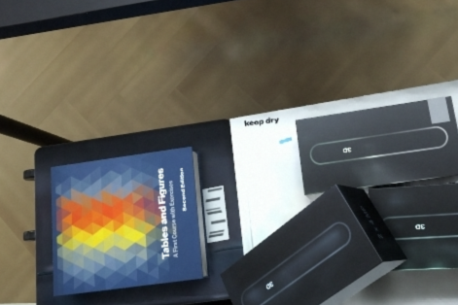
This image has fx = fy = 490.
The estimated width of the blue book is 241 millimeters.
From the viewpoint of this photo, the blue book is 758 millimeters away.
